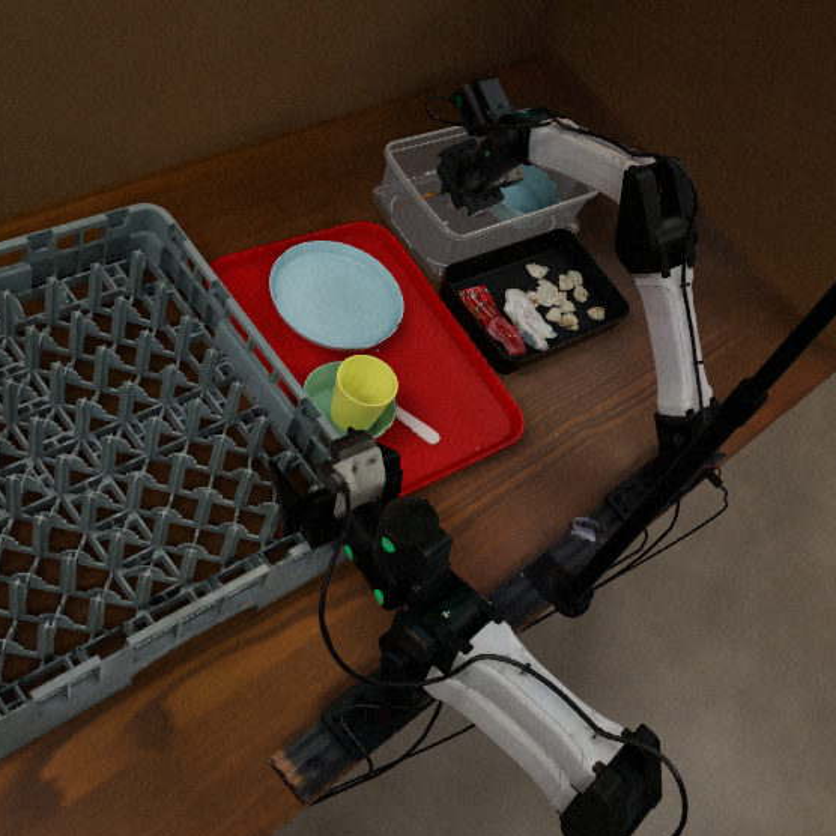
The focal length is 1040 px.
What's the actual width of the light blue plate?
Roughly 0.18 metres.
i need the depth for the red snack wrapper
Roughly 1.53 metres.
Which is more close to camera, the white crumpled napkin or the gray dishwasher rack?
The gray dishwasher rack.
